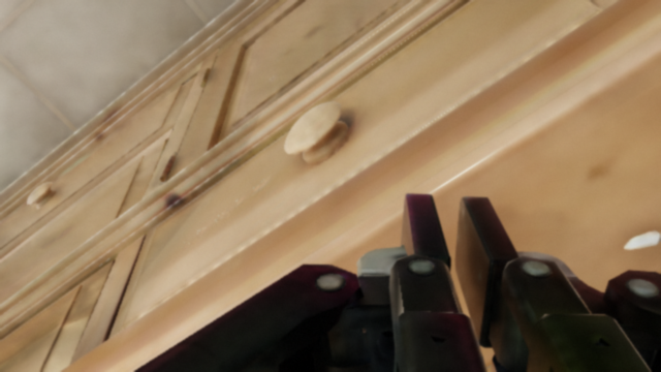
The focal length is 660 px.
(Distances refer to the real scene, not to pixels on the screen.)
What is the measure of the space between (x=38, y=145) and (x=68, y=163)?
154mm

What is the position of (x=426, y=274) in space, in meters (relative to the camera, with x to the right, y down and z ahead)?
(0.018, 0.017, 0.125)

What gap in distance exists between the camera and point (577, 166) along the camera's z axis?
0.220 m

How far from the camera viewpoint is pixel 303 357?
5.30 inches

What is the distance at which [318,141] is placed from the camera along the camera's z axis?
1.306 ft

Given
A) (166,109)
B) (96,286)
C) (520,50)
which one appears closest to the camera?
(520,50)

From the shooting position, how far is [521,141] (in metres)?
0.216

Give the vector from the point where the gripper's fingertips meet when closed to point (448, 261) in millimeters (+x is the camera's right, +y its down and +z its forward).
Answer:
(-4, 4, -36)

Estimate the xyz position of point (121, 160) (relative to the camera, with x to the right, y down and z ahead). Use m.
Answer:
(-0.263, -0.032, 0.834)

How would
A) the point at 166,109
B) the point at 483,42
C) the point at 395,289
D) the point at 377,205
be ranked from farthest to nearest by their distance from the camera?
the point at 166,109, the point at 483,42, the point at 377,205, the point at 395,289

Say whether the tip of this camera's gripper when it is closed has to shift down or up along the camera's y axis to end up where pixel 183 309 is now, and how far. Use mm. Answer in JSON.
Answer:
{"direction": "down", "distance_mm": 40}

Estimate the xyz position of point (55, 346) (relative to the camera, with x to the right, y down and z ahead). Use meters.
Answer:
(-0.200, 0.117, 0.482)

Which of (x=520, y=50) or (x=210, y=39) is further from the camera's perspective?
(x=210, y=39)

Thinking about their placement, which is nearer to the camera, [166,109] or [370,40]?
[370,40]

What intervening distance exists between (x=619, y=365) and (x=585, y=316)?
0.48 inches

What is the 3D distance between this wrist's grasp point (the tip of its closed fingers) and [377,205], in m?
0.063

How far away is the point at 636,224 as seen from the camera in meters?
0.233

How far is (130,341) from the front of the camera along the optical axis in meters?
0.285

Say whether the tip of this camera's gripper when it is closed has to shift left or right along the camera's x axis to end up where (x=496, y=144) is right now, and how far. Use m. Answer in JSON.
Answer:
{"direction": "right", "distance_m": 0.026}

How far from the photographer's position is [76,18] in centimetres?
106.7

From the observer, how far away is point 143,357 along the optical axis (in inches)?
10.58

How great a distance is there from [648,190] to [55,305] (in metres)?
0.473

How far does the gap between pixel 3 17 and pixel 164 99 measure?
352 mm

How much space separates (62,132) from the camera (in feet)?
3.823

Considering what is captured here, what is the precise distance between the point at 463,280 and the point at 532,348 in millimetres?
54

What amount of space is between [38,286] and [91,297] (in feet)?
0.338

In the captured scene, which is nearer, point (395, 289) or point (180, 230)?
point (395, 289)
